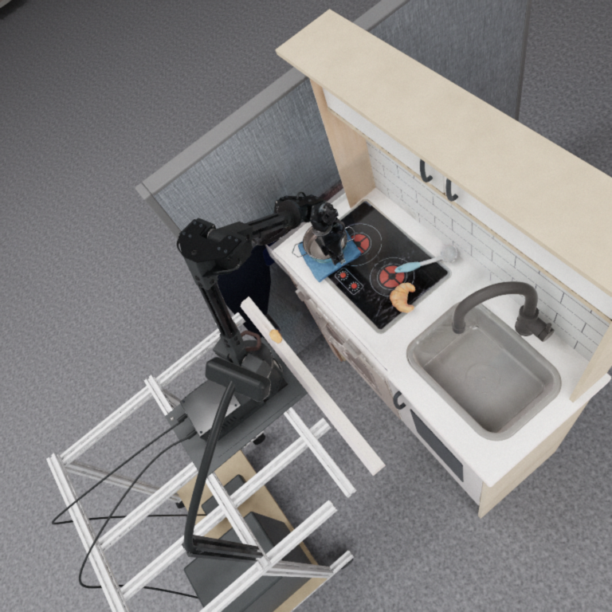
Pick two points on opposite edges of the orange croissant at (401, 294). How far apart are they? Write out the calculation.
Actual span ≈ 5.9 cm
Endpoints: (401, 311), (402, 282)
Span in pixels = √((402 − 401)² + (311 − 282)²) = 29 px
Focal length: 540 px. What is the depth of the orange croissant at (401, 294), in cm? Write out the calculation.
Distance = focal length × actual span ÷ span in pixels = 540 × 5.9 ÷ 29 = 109.9 cm
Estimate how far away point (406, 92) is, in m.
0.743
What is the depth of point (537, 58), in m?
2.110
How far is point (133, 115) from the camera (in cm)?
260.8
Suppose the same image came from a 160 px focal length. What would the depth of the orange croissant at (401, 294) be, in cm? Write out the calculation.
Distance = focal length × actual span ÷ span in pixels = 160 × 5.9 ÷ 29 = 32.6 cm
